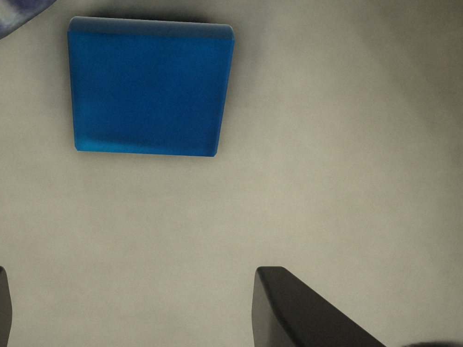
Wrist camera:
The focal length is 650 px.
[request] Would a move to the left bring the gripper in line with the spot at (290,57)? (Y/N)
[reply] N.
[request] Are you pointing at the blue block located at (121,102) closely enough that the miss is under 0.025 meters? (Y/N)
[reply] Y.
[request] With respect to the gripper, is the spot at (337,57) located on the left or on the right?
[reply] Right.
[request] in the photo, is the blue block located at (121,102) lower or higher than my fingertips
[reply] Higher.
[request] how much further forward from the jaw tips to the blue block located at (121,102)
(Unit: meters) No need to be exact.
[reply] 0.04 meters.
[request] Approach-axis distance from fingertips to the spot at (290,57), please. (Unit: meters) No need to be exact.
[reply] 0.05 meters.
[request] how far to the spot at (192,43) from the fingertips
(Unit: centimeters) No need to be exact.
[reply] 4 centimeters.
